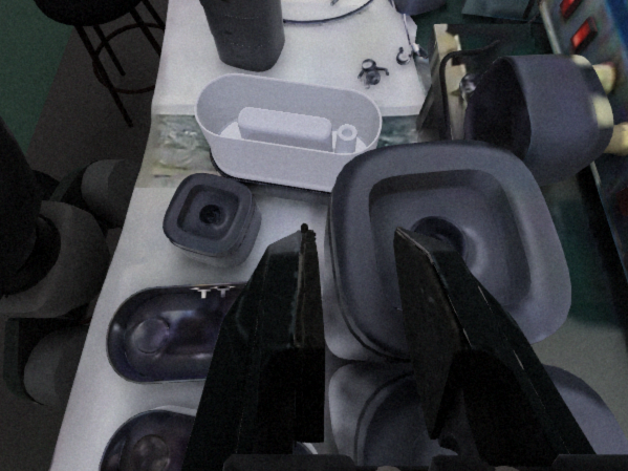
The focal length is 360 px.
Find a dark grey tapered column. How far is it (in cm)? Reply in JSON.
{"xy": [263, 27], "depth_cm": 40.5}
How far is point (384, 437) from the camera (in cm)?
10.1
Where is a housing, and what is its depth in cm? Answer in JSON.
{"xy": [564, 98], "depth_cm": 21.4}
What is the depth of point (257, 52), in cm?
43.3
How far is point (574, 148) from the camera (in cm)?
21.6
